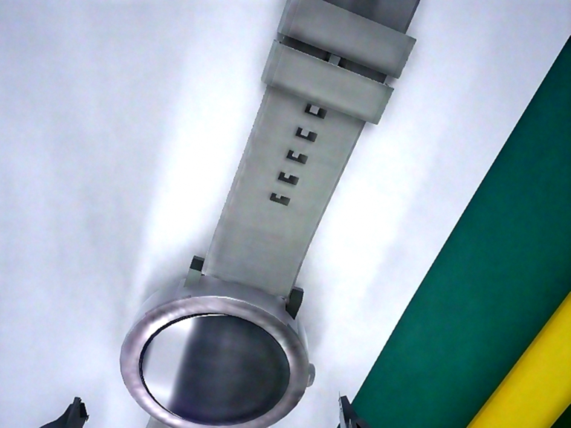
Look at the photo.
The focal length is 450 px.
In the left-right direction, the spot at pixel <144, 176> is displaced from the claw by 0.6 in to the left.
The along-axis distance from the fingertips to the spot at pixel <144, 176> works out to 0.6 in.
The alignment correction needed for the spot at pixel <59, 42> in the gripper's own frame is 1.1 in to the left and 3.0 in up.
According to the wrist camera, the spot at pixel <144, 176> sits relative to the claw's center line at 1.8 in up.
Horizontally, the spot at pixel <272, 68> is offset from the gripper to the right.
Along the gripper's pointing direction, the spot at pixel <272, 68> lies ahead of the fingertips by 0.4 in.
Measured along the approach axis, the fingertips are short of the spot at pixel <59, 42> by 0.6 in.
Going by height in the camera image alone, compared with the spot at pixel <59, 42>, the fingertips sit lower.
